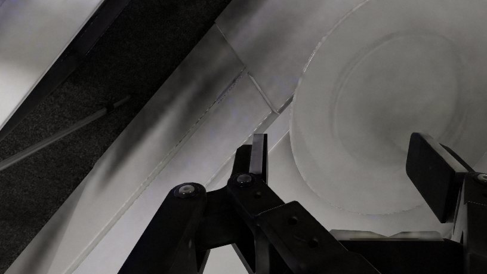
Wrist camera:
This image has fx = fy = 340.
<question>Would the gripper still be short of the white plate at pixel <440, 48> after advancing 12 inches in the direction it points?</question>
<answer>No.</answer>
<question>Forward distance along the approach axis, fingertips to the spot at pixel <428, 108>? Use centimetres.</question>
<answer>18.0 centimetres.</answer>
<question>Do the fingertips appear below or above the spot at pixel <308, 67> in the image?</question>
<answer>Below.</answer>
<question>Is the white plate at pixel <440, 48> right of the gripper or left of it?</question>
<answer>Right.</answer>
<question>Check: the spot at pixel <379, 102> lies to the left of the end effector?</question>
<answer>No.</answer>
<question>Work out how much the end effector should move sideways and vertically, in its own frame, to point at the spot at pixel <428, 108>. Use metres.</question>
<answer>Right by 0.135 metres, down by 0.049 metres.</answer>
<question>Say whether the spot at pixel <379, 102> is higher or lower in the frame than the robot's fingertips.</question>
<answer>Higher.</answer>
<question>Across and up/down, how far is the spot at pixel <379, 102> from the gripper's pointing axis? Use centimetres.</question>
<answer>Right by 7.8 centimetres, down by 3.7 centimetres.</answer>
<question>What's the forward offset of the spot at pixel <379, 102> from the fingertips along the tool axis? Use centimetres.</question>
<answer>16.6 centimetres.</answer>
